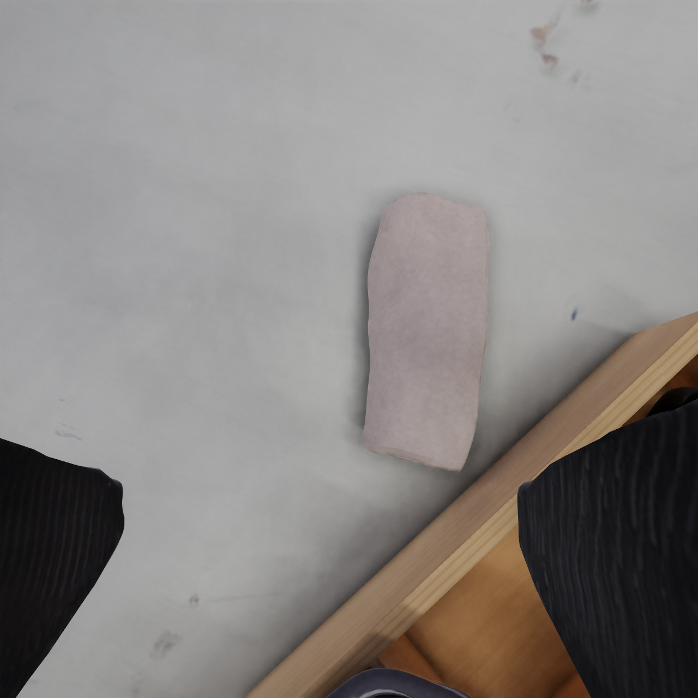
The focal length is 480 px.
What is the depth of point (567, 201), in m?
0.209
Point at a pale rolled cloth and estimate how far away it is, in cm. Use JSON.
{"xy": [420, 237], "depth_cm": 17.9}
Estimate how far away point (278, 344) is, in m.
0.209
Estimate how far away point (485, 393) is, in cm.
20.2
